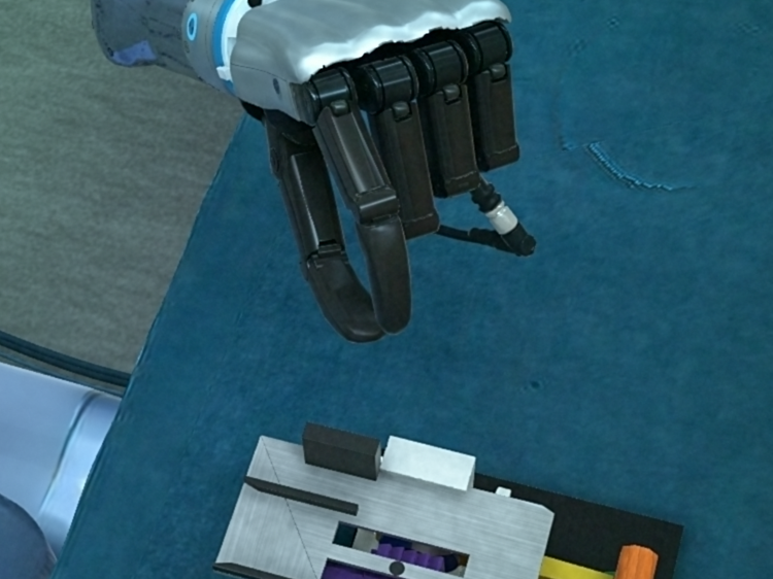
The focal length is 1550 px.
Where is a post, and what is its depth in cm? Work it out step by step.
Position in the image: (403, 455)
Endpoints: (384, 453), (473, 476)
Span in the image = √((473 - 384)² + (476 - 453)²) = 92 px
Real span ≈ 4.2 cm
Depth = focal length · real span / span in the image = 1550 · 4.2 / 92 = 70.8 cm
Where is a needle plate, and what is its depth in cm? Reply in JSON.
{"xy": [273, 543], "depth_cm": 69.3}
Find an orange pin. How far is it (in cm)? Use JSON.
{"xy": [640, 558], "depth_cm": 69.9}
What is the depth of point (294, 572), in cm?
68.5
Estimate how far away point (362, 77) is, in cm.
51.0
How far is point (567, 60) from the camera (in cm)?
95.3
